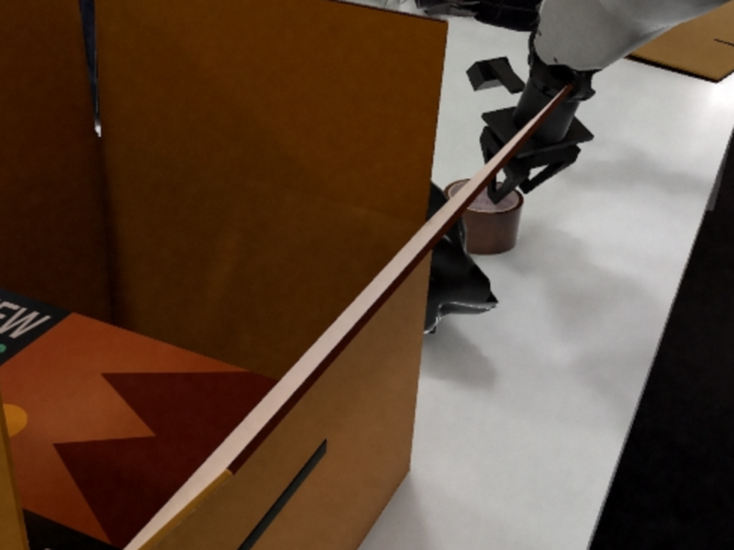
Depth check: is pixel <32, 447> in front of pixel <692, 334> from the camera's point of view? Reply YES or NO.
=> YES
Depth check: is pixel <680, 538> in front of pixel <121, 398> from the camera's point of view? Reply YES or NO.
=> NO
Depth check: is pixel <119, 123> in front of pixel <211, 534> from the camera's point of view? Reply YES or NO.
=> NO
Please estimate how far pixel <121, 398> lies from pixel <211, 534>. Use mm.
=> about 118 mm
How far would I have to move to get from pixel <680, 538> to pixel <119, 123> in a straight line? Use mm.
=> about 1385 mm
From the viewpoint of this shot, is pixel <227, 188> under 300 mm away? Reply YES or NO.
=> NO
